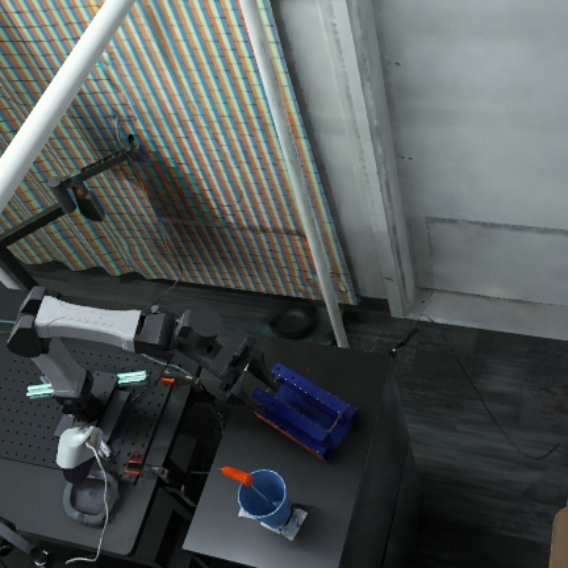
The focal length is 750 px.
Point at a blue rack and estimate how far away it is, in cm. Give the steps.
Pixel: (285, 412)
Opposite edges: (285, 434), (318, 386)
Size in the image = sqrt((318 - 285)**2 + (434 - 386)**2) = 58 px
Actual size ~ 12.0 cm
Depth = focal length * actual size / size in the image = 750 * 12.0 / 58 = 155.2 cm
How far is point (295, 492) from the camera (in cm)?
151.9
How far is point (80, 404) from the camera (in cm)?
164.1
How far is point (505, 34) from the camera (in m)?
1.83
